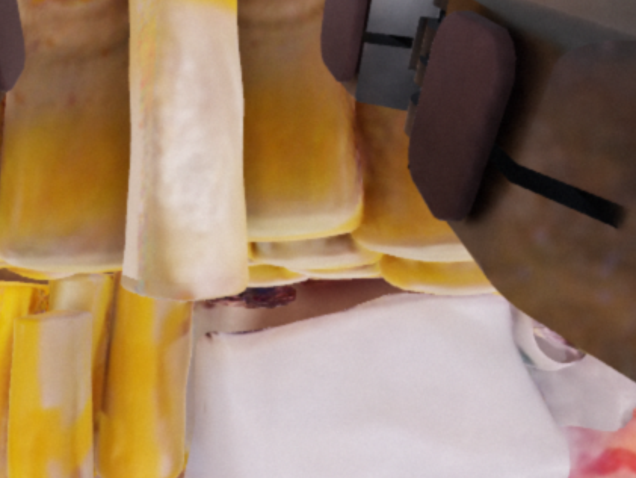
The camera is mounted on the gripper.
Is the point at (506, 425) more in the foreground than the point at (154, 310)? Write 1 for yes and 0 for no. 0
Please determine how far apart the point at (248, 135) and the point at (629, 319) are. 17 centimetres
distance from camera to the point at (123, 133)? 20 centimetres
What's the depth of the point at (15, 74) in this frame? 11 centimetres
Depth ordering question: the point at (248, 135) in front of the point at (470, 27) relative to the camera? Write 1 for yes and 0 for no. 0
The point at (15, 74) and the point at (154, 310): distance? 47 centimetres
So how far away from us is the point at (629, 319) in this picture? 7 centimetres
